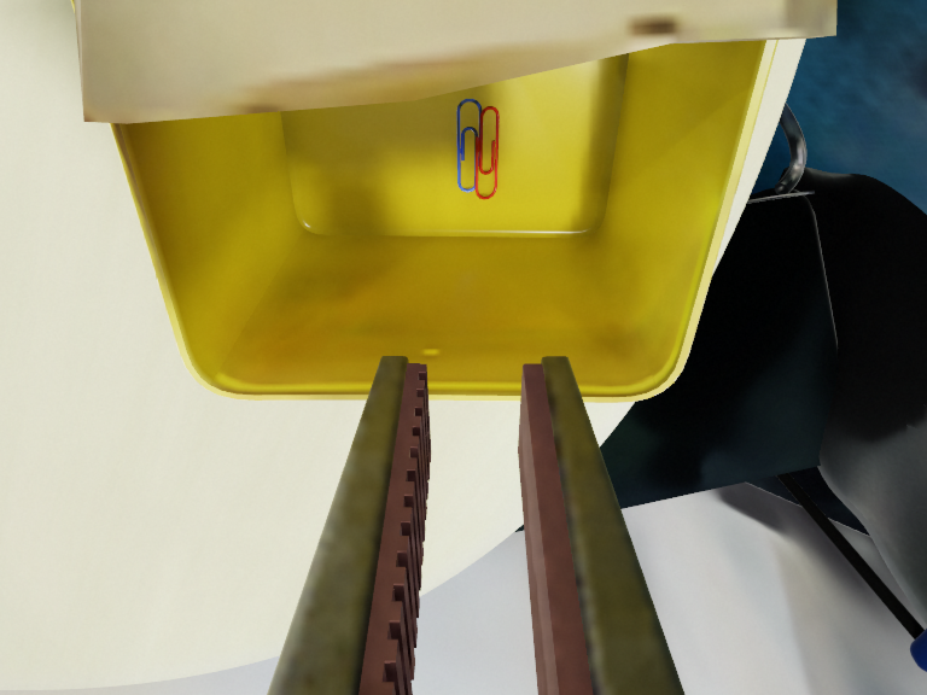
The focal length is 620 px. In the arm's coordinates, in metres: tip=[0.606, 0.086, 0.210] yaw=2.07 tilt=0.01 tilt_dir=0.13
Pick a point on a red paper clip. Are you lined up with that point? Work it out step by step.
Red paper clip: at (497, 122)
Where the gripper would land: (475, 139)
Gap right in the picture ≈ 0.008 m
Gap up in the picture ≈ 0.006 m
Picture right, in the arm's axes = (cos(yaw), sin(yaw)) = (cos(2.07), sin(2.07)) = (-0.479, 0.878)
Picture up, in the arm's axes = (-sin(yaw), cos(yaw)) = (-0.878, -0.479)
Move = gap right · picture right + gap up · picture up = 0.008 · (-0.479, 0.878) + 0.006 · (-0.878, -0.479) = (-0.009, 0.004) m
Goal = tip + move = (0.606, 0.086) + (-0.009, 0.004) = (0.597, 0.090) m
Length of the move = √((-0.009)² + 0.004²) = 0.010 m
Lined up (within 0.02 m)? 0.010 < 0.02, so yes
